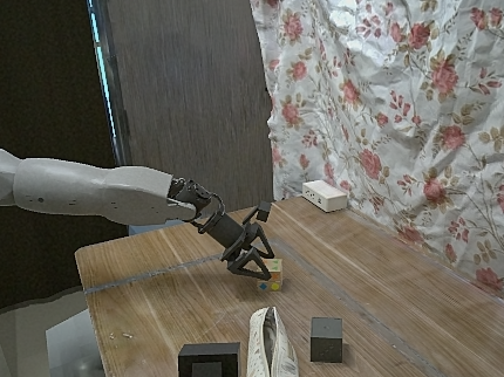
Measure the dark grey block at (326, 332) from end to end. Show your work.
Real size ≈ 7.4 cm
Opposite edges: (326, 317), (326, 362)
Size in the image = 362 - 317 = 45 px
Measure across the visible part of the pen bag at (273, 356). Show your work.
Real size ≈ 8.3 cm
Opposite edges: (248, 356), (297, 356)
Size in the image = 297 - 248 = 49 px
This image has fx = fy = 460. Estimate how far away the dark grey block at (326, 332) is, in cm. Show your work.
Depth = focal length × real size / size in the image = 460 × 7.4 / 45 = 75.6 cm
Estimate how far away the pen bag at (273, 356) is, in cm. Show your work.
Depth = focal length × real size / size in the image = 460 × 8.3 / 49 = 77.9 cm
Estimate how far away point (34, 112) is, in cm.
208.2
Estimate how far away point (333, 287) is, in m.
0.972
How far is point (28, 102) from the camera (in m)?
2.056
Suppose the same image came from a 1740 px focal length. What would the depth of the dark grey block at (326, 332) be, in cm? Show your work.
Depth = focal length × real size / size in the image = 1740 × 7.4 / 45 = 286.1 cm
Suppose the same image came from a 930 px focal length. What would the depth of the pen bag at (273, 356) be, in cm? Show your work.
Depth = focal length × real size / size in the image = 930 × 8.3 / 49 = 157.5 cm
